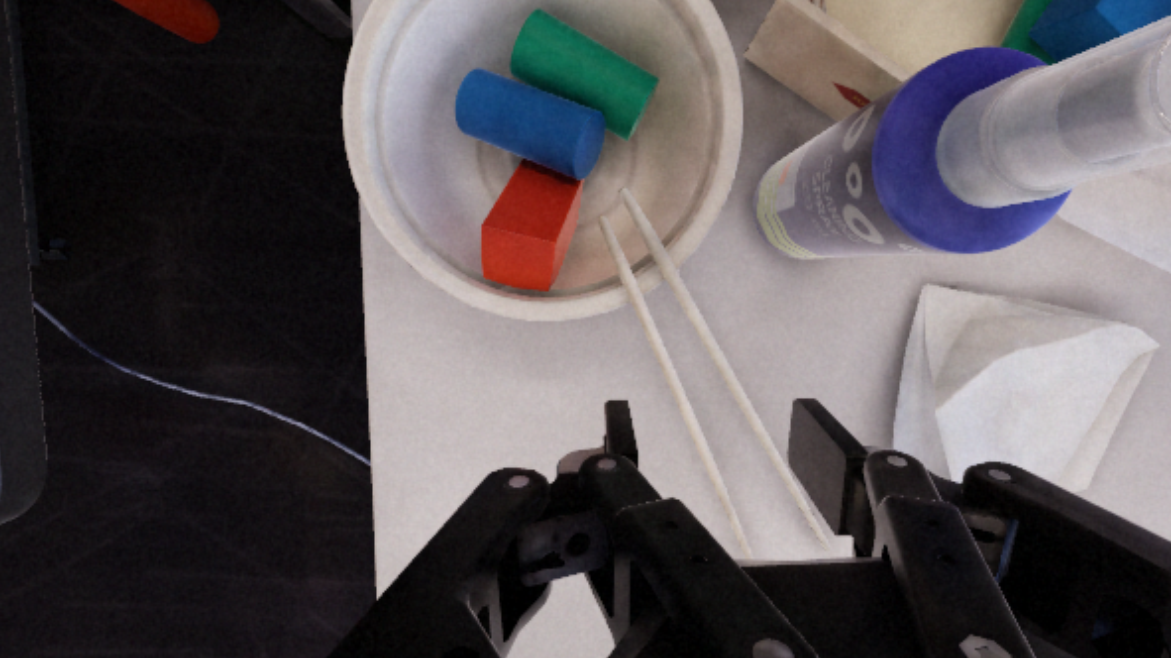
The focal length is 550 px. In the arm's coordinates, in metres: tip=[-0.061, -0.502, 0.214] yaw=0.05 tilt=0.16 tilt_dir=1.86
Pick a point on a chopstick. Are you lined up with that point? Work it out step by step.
Chopstick: at (629, 199)
Spot straight below the gripper: (671, 357)
Gap right in the picture: about -0.022 m
Gap up in the picture: about 0.071 m
Picture right, in the arm's axes = (cos(yaw), sin(yaw)) = (cos(0.05), sin(0.05)) = (0.999, 0.050)
Picture up, in the arm's axes = (-sin(yaw), cos(yaw)) = (-0.050, 0.999)
Move = gap right * picture right + gap up * picture up = -0.022 * (0.999, 0.050) + 0.071 * (-0.050, 0.999) = (-0.026, 0.070) m
Target = tip + move = (-0.061, -0.502) + (-0.026, 0.070) = (-0.087, -0.432) m
Distance to move = sqrt((-0.026)^2 + 0.070^2) = 0.075 m
Lined up (within 0.02 m)? 0.075 >= 0.02, so no
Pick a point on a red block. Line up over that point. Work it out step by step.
Red block: at (510, 244)
Spot straight below the gripper: (671, 357)
Gap right in the picture: about -0.068 m
Gap up in the picture: about 0.055 m
Picture right, in the arm's axes = (cos(yaw), sin(yaw)) = (cos(0.05), sin(0.05)) = (0.999, 0.050)
Picture up, in the arm's axes = (-sin(yaw), cos(yaw)) = (-0.050, 0.999)
Move = gap right * picture right + gap up * picture up = -0.068 * (0.999, 0.050) + 0.055 * (-0.050, 0.999) = (-0.071, 0.052) m
Target = tip + move = (-0.061, -0.502) + (-0.071, 0.052) = (-0.132, -0.450) m
Distance to move = sqrt((-0.071)^2 + 0.052^2) = 0.088 m
Already lined up (within 0.02 m)? 0.088 >= 0.02, so no
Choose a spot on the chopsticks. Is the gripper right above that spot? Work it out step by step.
Chopsticks: at (686, 411)
Spot straight below the gripper: (671, 357)
Gap right in the picture: about 0.003 m
Gap up in the picture: about -0.015 m
Picture right, in the arm's axes = (cos(yaw), sin(yaw)) = (cos(0.05), sin(0.05)) = (0.999, 0.050)
Picture up, in the arm's axes = (-sin(yaw), cos(yaw)) = (-0.050, 0.999)
Move = gap right * picture right + gap up * picture up = 0.003 * (0.999, 0.050) + (-0.015) * (-0.050, 0.999) = (0.004, -0.015) m
Target = tip + move = (-0.061, -0.502) + (0.004, -0.015) = (-0.057, -0.517) m
Distance to move = sqrt(0.004^2 + (-0.015)^2) = 0.016 m
Lined up (within 0.02 m)? 0.016 < 0.02, so yes
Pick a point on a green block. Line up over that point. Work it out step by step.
Green block: at (631, 94)
Spot straight below the gripper: (671, 357)
Gap right in the picture: about -0.021 m
Gap up in the picture: about 0.118 m
Picture right, in the arm's axes = (cos(yaw), sin(yaw)) = (cos(0.05), sin(0.05)) = (0.999, 0.050)
Picture up, in the arm's axes = (-sin(yaw), cos(yaw)) = (-0.050, 0.999)
Move = gap right * picture right + gap up * picture up = -0.021 * (0.999, 0.050) + 0.118 * (-0.050, 0.999) = (-0.027, 0.117) m
Target = tip + move = (-0.061, -0.502) + (-0.027, 0.117) = (-0.088, -0.385) m
Distance to move = sqrt((-0.027)^2 + 0.117^2) = 0.120 m
Already lined up (within 0.02 m)? 0.120 >= 0.02, so no
